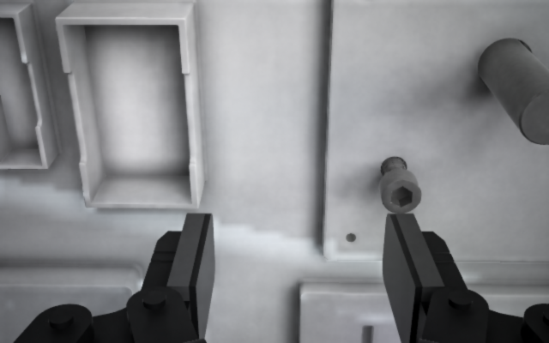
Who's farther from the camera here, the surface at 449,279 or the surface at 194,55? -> surface at 194,55
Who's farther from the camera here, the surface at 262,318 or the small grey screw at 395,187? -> surface at 262,318
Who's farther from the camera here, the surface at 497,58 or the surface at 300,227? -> surface at 300,227
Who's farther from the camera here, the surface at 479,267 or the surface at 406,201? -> surface at 479,267
